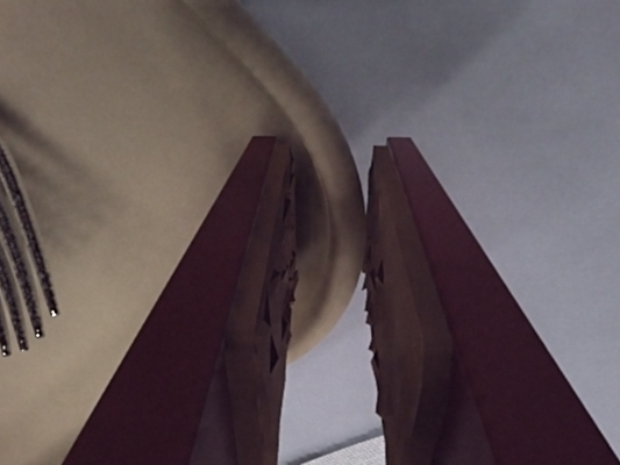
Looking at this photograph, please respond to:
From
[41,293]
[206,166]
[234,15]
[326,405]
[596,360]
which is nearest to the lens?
[234,15]

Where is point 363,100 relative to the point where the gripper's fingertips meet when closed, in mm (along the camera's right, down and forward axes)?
(9, -26, 31)

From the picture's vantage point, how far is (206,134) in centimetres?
6.8

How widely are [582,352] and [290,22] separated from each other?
0.388 feet

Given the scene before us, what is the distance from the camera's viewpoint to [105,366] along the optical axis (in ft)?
0.339

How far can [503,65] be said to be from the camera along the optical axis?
9.1 centimetres

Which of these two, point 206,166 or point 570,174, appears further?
point 570,174

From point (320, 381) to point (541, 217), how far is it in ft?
0.288

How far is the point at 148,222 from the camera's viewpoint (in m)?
0.079

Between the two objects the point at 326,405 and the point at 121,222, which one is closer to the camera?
the point at 121,222

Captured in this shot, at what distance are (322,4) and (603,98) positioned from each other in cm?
6.1

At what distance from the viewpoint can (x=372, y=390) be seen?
0.149 meters

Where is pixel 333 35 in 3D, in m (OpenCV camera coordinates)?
(0.005, -0.042, 0.094)

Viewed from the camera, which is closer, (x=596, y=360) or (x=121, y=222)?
(x=121, y=222)

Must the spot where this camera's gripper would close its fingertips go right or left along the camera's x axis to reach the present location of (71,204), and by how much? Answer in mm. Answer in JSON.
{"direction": "left", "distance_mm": 45}

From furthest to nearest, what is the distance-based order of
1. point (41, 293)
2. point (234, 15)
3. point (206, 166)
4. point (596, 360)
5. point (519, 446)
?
point (596, 360), point (41, 293), point (206, 166), point (234, 15), point (519, 446)

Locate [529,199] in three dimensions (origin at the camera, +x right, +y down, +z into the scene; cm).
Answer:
(5.2, -0.8, 10.5)

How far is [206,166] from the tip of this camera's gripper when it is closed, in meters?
0.021

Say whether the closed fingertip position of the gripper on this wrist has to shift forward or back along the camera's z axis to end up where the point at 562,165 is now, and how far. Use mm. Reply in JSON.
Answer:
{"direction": "forward", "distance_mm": 31}

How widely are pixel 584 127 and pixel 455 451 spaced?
0.090 metres

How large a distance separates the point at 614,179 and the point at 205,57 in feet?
0.303

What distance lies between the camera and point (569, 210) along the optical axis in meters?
0.105

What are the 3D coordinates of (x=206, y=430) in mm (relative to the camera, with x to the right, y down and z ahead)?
(-6, 12, 26)

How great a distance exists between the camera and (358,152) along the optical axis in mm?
107

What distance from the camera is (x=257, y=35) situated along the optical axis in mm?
48

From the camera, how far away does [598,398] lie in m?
0.134
